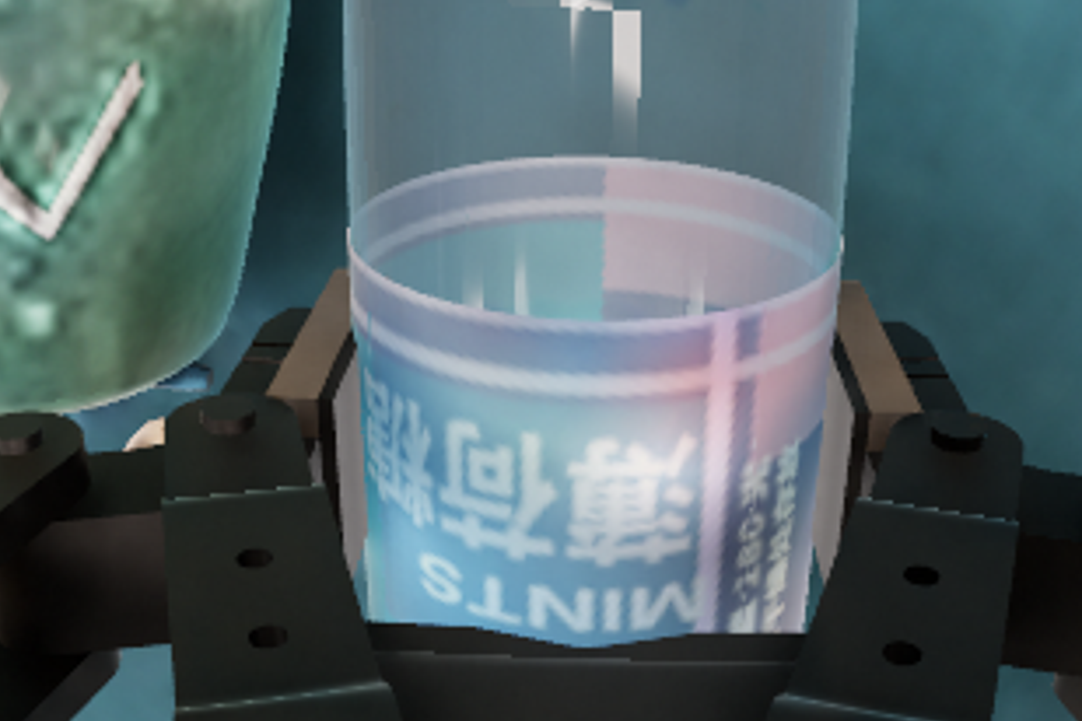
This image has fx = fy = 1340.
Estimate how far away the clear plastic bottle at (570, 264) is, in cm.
12.9
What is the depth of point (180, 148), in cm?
17.2
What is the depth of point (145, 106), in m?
0.165
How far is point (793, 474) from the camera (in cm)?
12.9
